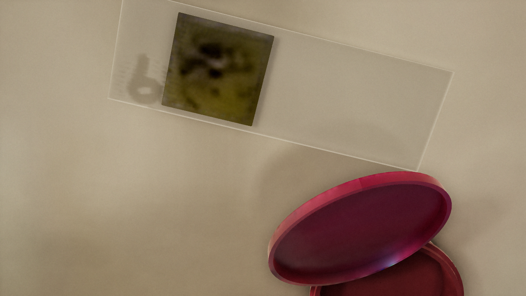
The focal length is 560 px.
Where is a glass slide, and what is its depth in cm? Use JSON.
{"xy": [365, 105], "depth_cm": 13.1}
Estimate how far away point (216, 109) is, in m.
0.132
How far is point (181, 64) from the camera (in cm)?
12.8
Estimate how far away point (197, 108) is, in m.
0.132
